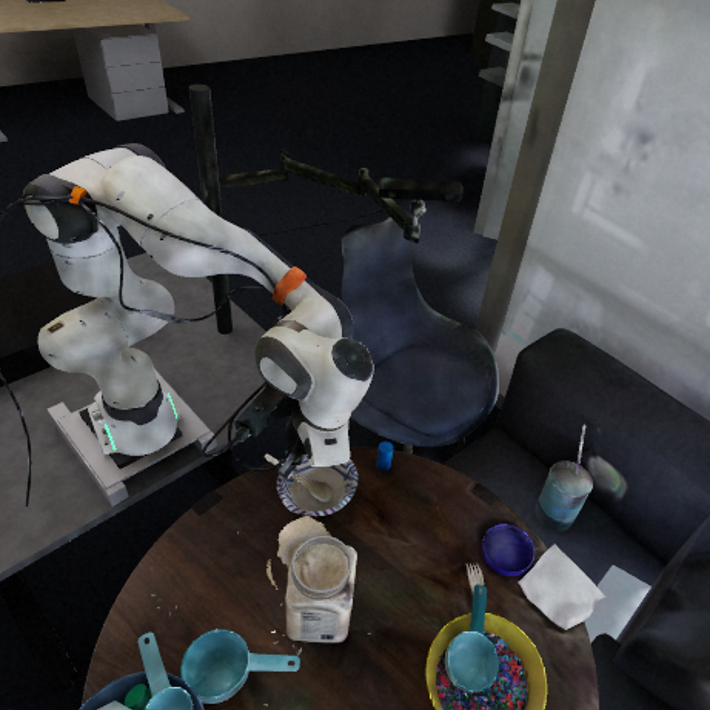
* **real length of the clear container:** 166 mm
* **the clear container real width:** 97 mm
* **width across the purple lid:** 97 mm
